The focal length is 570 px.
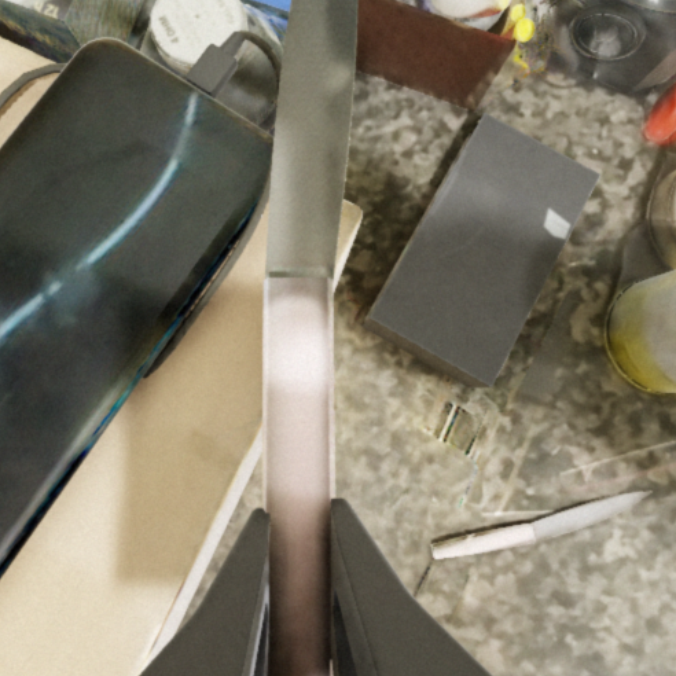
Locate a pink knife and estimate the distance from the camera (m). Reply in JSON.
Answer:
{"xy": [305, 87], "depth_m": 0.119}

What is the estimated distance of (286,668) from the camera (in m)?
0.103

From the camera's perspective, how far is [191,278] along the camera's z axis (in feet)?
0.499

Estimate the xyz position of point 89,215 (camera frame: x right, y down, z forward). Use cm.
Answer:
(-6.8, -3.4, 15.1)

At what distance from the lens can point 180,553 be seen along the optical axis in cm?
15.3

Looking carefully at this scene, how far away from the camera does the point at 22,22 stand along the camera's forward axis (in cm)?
41.0

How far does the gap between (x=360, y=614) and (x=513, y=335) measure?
0.375 m

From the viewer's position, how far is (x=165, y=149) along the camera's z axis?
0.155m

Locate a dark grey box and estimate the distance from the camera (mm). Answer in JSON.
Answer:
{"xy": [491, 282], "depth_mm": 426}

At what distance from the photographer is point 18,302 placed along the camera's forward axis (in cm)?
14.8

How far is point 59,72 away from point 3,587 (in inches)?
5.66

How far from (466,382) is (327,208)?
0.359m

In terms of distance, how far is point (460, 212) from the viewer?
429 mm

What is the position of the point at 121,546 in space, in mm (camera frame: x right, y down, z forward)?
(-57, 55, 152)

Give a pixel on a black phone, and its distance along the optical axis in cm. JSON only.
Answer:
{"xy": [95, 248], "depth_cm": 15.1}

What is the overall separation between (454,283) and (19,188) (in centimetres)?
32.3

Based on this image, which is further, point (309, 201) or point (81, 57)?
point (81, 57)

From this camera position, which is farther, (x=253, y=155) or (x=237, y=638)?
(x=253, y=155)

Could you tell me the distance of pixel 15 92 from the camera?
0.516 feet
